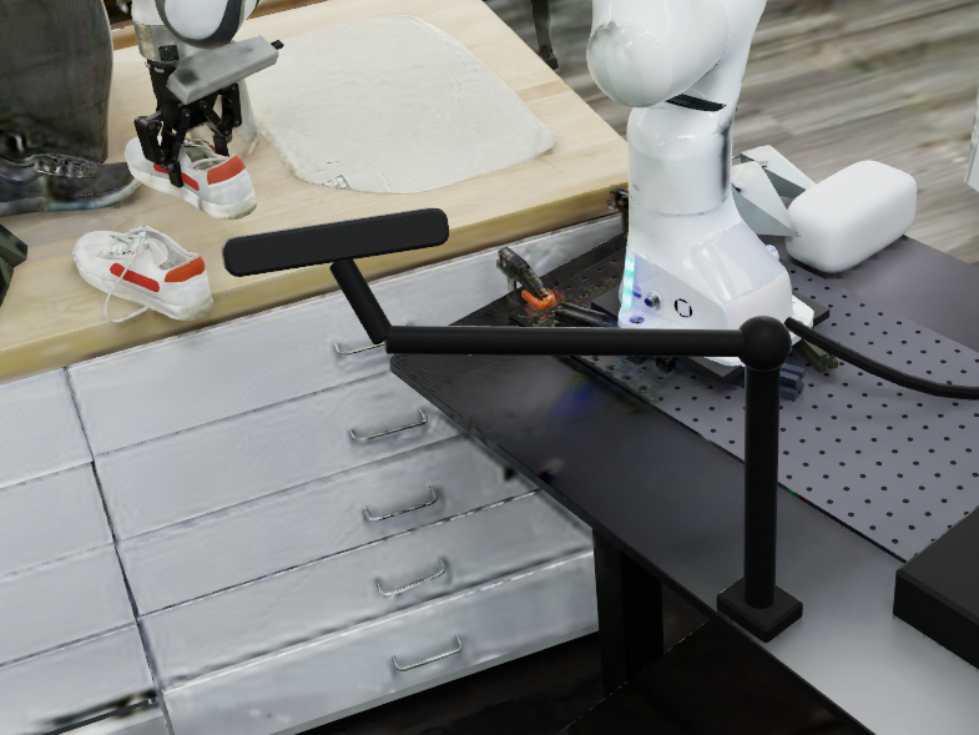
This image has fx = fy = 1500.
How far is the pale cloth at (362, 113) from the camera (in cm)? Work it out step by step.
True span ~ 36.9 cm
Endpoints: (265, 137), (501, 79)
Span in the image = sqrt((501 - 265)**2 + (137 - 79)**2) = 243 px
Distance from the camera = focal length * true span / span in the image = 1500 * 36.9 / 243 = 227.8 cm
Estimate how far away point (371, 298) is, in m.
1.14
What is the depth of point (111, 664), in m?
2.07
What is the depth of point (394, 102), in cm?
222.8
